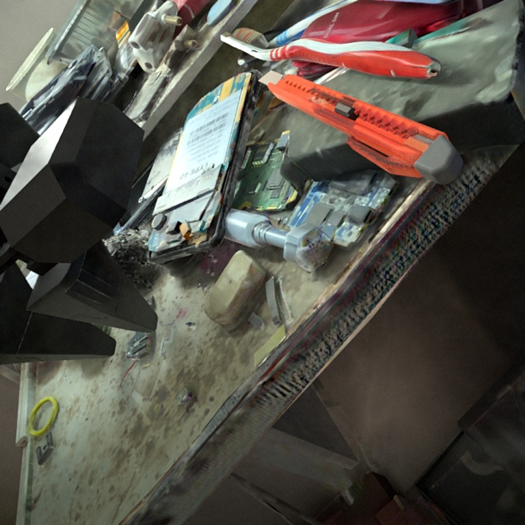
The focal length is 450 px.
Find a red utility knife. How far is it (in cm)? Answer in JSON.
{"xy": [401, 143], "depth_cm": 14.4}
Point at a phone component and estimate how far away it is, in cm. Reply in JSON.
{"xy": [201, 192], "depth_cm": 24.1}
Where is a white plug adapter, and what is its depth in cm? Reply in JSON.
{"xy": [145, 41], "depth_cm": 31.3}
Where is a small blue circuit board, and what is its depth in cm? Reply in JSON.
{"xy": [335, 202], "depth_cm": 19.8}
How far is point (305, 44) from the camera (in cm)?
22.3
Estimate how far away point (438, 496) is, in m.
0.579
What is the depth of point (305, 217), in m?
0.207
